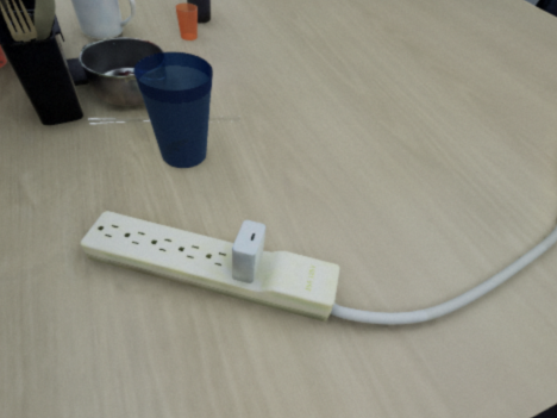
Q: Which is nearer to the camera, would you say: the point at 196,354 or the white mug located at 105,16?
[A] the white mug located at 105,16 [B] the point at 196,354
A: B
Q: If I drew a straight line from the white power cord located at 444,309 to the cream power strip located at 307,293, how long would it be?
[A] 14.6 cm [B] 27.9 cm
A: A
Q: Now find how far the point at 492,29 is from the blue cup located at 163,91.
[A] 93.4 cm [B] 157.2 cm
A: A
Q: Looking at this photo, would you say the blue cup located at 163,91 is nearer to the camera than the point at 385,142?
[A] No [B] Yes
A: B
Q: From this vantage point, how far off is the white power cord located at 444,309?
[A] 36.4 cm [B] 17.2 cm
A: A
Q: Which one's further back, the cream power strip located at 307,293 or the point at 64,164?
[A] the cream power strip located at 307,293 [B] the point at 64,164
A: B
